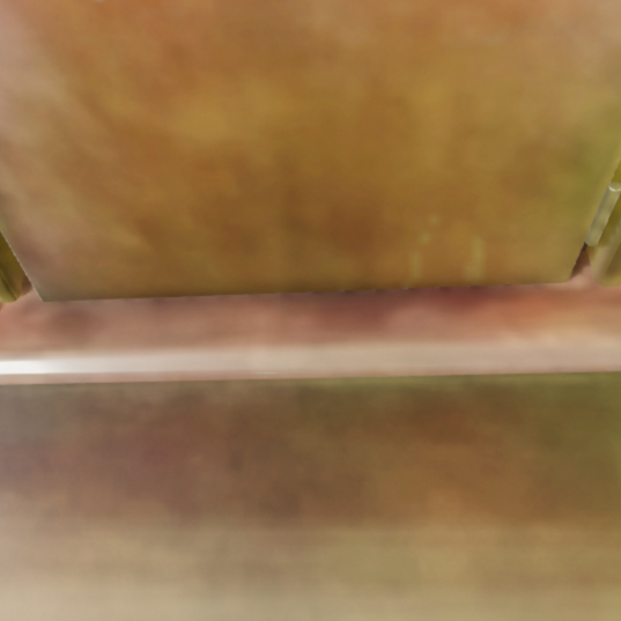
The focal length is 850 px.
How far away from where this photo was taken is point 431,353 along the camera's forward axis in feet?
0.777

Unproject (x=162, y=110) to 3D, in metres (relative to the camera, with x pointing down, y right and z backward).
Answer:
(-0.042, -0.031, -0.173)

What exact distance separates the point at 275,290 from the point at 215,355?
0.083ft

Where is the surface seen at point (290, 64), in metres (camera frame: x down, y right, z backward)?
(-0.049, -0.004, -0.163)

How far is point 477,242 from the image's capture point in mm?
224

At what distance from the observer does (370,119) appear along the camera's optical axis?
0.179 meters

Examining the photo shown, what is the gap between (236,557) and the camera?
217 millimetres

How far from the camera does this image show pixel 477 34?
15.9 cm

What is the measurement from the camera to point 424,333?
23.8 cm

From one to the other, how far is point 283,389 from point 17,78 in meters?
0.114

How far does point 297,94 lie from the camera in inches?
6.73

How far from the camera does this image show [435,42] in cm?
16.0

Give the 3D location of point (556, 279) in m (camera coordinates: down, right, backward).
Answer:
(-0.010, 0.065, -0.243)

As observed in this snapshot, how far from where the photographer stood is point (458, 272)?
0.780 ft
